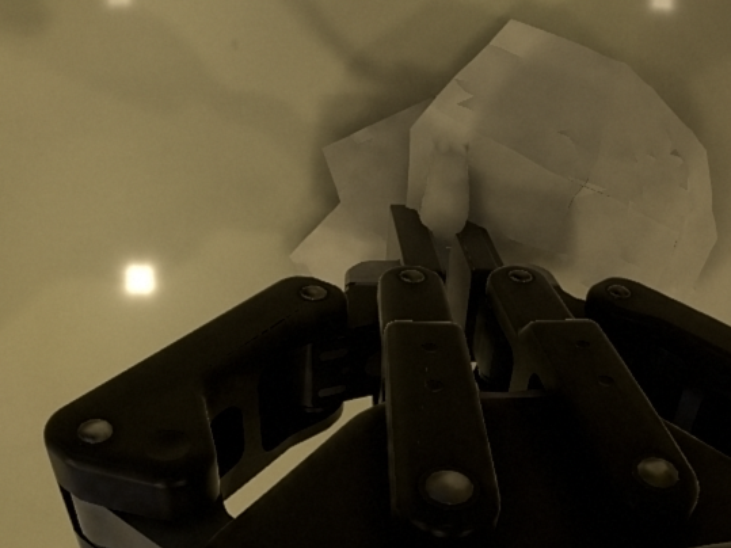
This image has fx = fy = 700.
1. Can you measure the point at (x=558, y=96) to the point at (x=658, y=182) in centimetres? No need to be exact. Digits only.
3
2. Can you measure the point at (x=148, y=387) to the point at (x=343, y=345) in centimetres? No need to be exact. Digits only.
4
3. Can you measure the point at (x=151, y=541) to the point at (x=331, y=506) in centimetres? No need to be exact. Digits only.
2
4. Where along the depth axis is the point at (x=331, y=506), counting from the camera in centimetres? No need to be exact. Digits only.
8
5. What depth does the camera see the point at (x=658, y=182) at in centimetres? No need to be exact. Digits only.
16
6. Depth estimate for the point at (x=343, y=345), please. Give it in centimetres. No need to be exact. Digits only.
12
